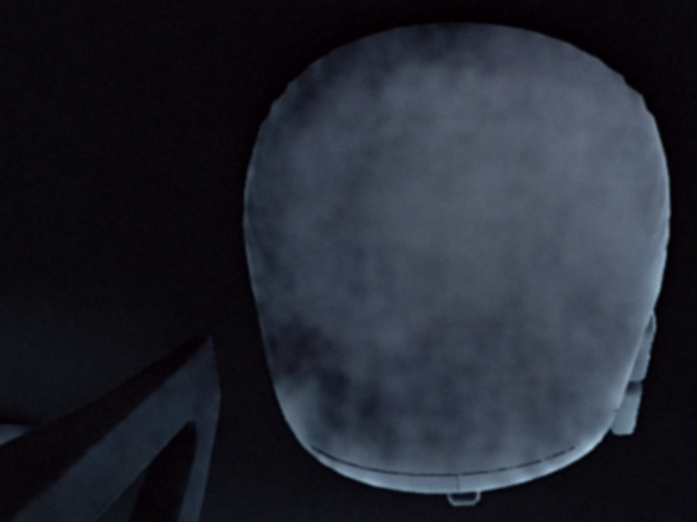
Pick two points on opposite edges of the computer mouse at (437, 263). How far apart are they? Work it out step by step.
Actual size ≈ 5.7 cm
Opposite edges: (247, 263), (664, 263)
Size in pixels = 664 - 247 = 417 px
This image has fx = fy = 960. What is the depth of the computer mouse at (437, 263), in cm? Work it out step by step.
Depth = focal length · actual size / size in pixels = 960 · 5.7 / 417 = 13.1 cm
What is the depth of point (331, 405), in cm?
13.8
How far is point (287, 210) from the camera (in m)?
0.123
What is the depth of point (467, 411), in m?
0.134
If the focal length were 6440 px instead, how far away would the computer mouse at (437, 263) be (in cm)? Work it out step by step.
Depth = focal length · actual size / size in pixels = 6440 · 5.7 / 417 = 88.0 cm
